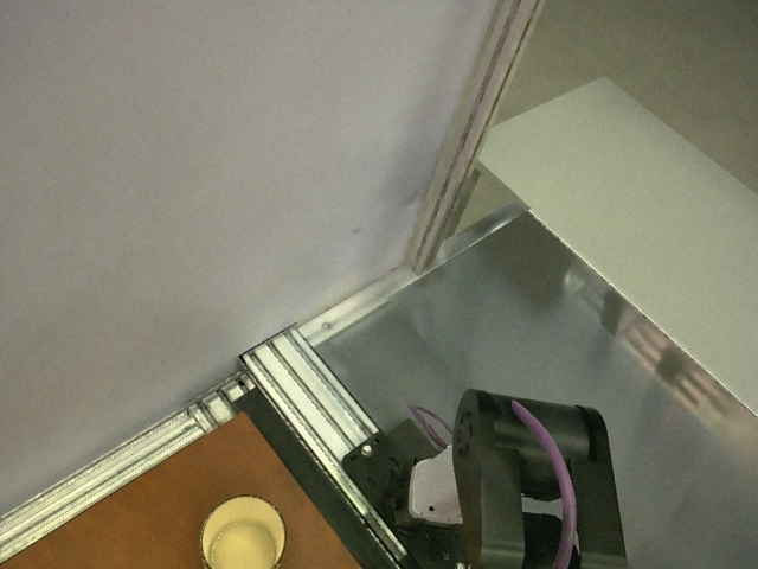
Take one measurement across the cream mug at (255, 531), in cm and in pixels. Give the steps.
Physical size ~ 9.0 cm
Endpoints: (200, 531), (287, 531)
Size in pixels = 287 - 200 = 87 px
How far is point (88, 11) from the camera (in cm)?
37.5
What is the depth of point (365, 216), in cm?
81.8
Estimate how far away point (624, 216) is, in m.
1.244
